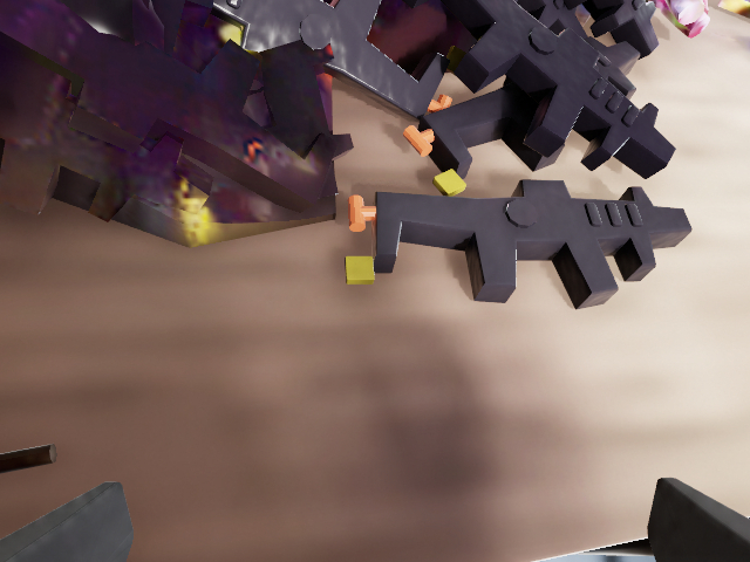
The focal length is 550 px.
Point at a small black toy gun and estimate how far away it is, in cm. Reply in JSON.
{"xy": [588, 224], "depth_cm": 17.1}
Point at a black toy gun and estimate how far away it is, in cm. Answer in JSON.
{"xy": [508, 41], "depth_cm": 17.5}
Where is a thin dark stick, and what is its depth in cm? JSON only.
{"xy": [34, 454], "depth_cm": 12.3}
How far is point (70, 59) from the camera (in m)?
0.125
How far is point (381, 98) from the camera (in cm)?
18.2
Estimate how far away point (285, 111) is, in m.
0.164
